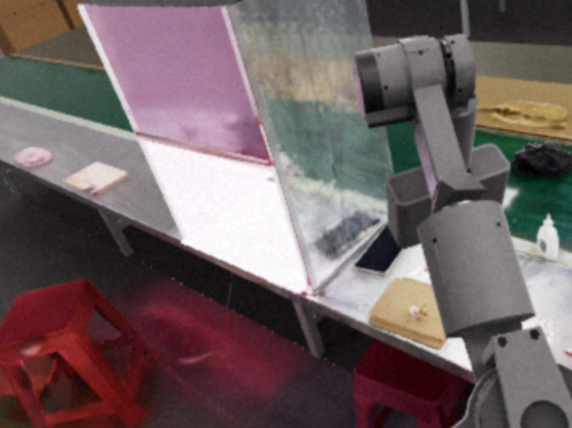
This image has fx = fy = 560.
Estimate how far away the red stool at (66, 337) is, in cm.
192.5
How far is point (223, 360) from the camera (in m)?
2.152
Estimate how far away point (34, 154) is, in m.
2.018
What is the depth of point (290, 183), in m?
1.008
